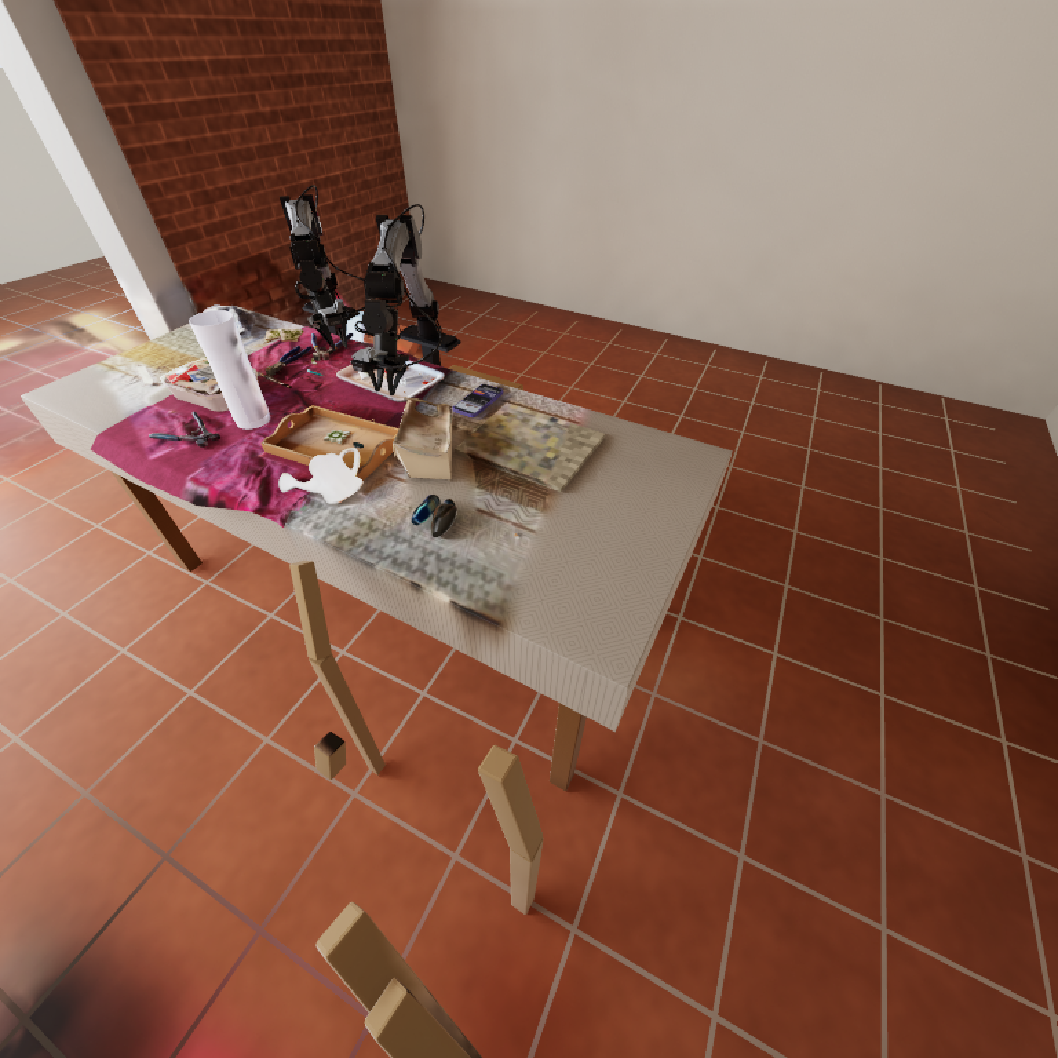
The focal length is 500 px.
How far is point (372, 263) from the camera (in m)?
1.183
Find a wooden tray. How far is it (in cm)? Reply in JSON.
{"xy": [318, 419], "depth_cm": 134.6}
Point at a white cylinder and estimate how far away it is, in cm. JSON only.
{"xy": [225, 350], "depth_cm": 117.5}
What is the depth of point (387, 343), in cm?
122.4
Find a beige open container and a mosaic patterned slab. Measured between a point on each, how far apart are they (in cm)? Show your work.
Beige open container: pixel (423, 444), depth ≈ 115.5 cm
Mosaic patterned slab: pixel (521, 452), depth ≈ 124.2 cm
Gap across the image ≈ 22.6 cm
Depth gap = 124.2 - 115.5 = 8.7 cm
Straight-line distance = √(gap across the image² + depth gap²) = √(22.6² + 8.7²) = 24.2 cm
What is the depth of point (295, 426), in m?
1.310
